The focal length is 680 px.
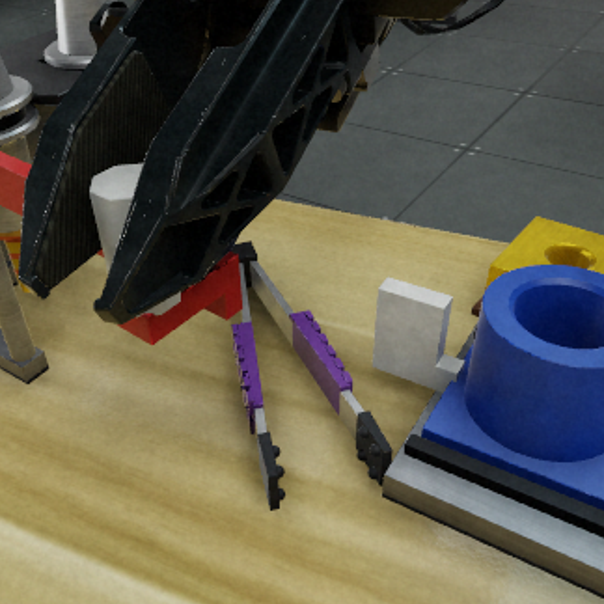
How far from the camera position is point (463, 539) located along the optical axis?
0.22 metres

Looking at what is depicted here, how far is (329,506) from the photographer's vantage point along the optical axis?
0.23 metres

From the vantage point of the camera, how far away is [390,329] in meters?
0.25

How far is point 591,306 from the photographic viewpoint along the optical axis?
0.23 metres

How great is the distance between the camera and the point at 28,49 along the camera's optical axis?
0.30 m

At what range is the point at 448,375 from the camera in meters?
0.25

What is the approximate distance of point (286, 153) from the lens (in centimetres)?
13.7

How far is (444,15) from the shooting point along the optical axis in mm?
135

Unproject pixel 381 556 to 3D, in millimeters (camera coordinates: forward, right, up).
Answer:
(215, 24, -80)

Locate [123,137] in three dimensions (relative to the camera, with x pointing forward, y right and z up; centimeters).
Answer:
(13.8, -3.7, 3.3)

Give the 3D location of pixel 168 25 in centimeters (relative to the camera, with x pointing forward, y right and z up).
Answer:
(15.2, -3.0, 6.1)

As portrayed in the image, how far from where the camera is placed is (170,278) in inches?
5.05
